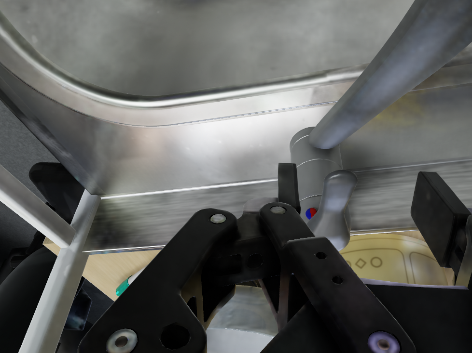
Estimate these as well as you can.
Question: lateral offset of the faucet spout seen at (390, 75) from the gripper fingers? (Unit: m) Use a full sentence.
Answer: The TCP must translate sideways to align with the faucet spout seen at (390, 75), by 0.014 meters to the right.

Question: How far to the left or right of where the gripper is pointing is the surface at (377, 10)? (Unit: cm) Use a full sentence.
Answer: The sideways correction needed to align the end effector with the surface at (377, 10) is 4.8 centimeters to the right.

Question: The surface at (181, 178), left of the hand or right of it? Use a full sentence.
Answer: Relative to my fingers, the surface at (181, 178) is on my left.

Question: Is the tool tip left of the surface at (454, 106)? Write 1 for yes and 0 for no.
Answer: 1

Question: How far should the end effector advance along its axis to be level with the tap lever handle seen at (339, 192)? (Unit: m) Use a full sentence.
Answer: For the fingertips to be even with the tap lever handle seen at (339, 192), the arm must advance 0.046 meters.

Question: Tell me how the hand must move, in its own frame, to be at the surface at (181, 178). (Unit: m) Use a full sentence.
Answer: In the gripper's frame, the offset from the fingertips to the surface at (181, 178) is 0.130 meters to the left, 0.098 meters down and 0.210 meters forward.

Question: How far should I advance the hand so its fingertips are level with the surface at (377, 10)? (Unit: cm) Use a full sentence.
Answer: Looking down the gripper's axis, the fingertips are behind the surface at (377, 10) by 19.9 centimeters.

